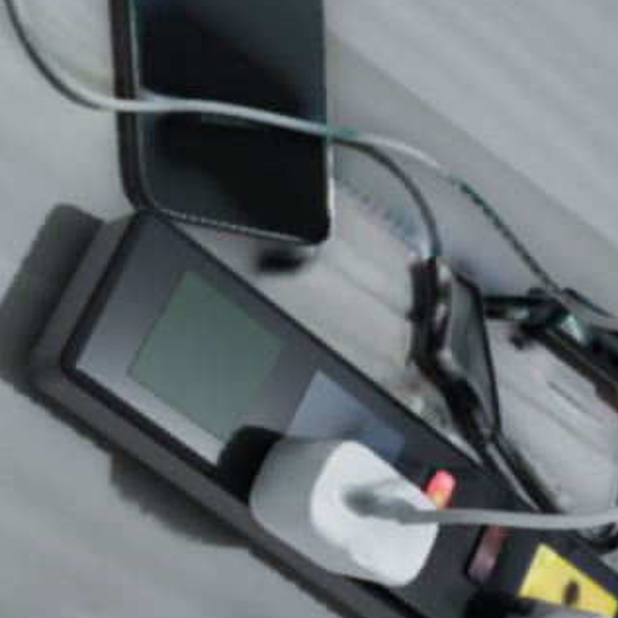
how far is pixel 579,243 from pixel 24,347 in real life
In cm, please. Just the number.
Answer:
23.7
What is the depth value of pixel 579,243, in cm? Just the number.
Answer:
56.2
Would you say pixel 239,85 sits under 100 cm away from the camera?
Answer:
yes
